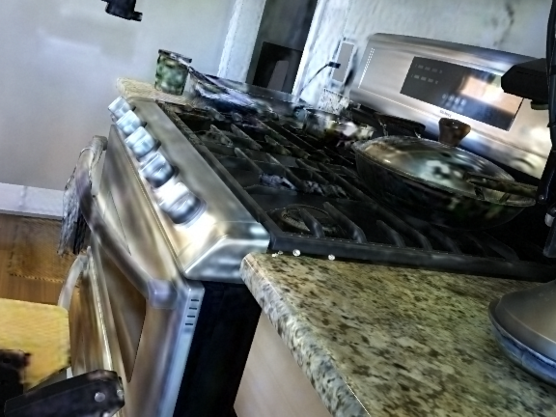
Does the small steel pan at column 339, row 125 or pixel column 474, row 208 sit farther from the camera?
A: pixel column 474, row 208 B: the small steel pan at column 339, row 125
B
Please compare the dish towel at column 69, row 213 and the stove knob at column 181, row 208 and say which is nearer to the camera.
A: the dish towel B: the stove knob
B
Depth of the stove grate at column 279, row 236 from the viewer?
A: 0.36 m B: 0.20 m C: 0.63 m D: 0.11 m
C
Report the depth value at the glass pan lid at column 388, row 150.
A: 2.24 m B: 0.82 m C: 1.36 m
B
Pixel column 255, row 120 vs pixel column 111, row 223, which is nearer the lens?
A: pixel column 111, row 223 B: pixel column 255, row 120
A
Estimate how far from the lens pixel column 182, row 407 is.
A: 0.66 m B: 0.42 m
A
